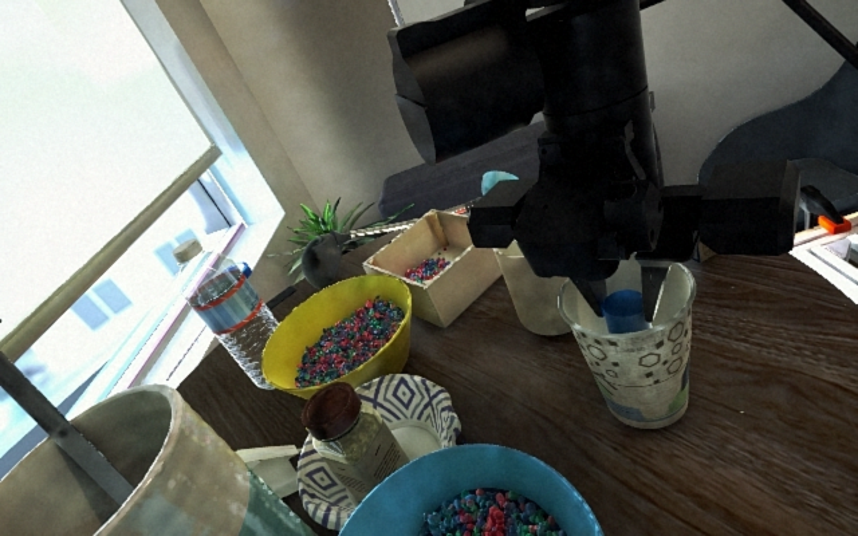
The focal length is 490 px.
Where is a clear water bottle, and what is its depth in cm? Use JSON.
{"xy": [236, 326], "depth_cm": 53.1}
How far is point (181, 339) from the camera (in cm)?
122.3
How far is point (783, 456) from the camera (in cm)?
32.2
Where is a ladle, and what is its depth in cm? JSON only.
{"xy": [323, 272], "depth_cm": 70.1}
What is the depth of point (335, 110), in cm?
176.0
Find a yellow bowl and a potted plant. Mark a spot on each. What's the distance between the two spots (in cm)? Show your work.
Yellow bowl: at (366, 328), depth ≈ 57.4 cm
Potted plant: at (314, 229), depth ≈ 158.4 cm
Gap across the image ≈ 35.5 cm
Depth gap = 158.4 - 57.4 = 101.0 cm
Total distance = sqrt(gap across the image^2 + depth gap^2) = sqrt(35.5^2 + 101.0^2) = 107.1 cm
